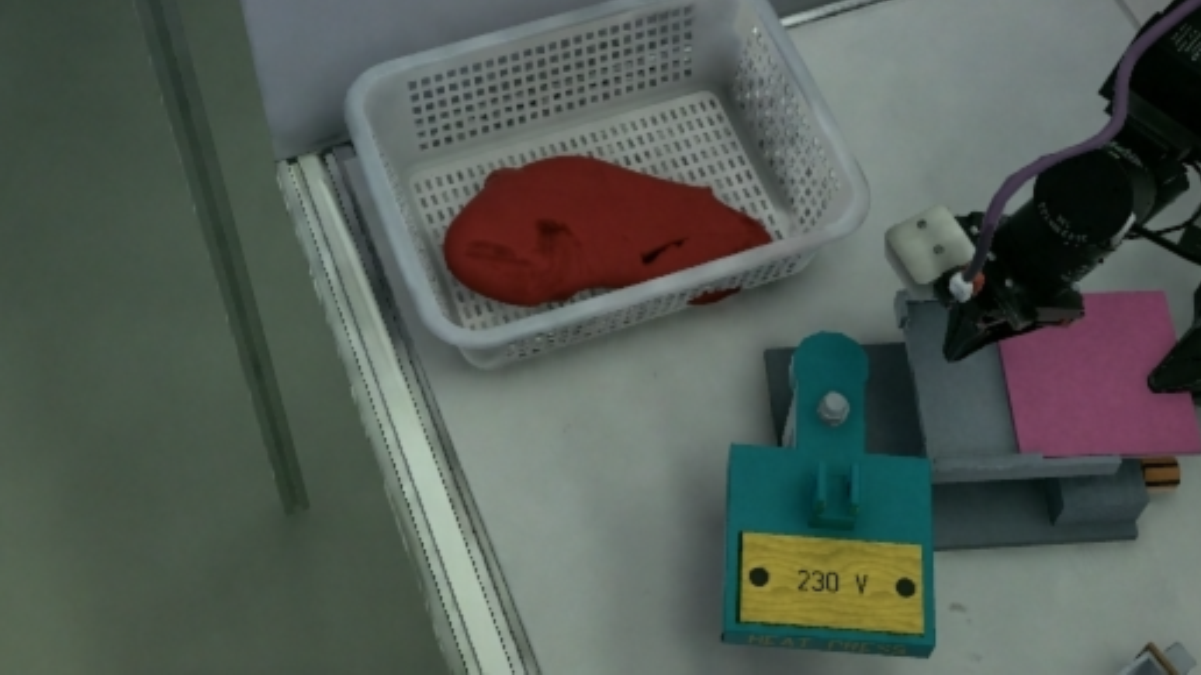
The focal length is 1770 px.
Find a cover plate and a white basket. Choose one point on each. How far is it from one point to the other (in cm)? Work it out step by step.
Cover plate: at (773, 594), depth ≈ 112.2 cm
White basket: at (713, 47), depth ≈ 147.5 cm
Difference in the image plane ≈ 38.9 cm
Depth difference = 147.5 - 112.2 = 35.3 cm
Distance = √(difference in the image plane² + depth difference²) = √(38.9² + 35.3²) = 52.5 cm
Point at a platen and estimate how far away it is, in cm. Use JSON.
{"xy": [1074, 368], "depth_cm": 125.5}
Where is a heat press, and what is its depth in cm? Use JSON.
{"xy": [936, 427], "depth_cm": 123.3}
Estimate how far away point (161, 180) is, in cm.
233.0
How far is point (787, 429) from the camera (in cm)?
129.5
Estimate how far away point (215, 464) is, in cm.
212.0
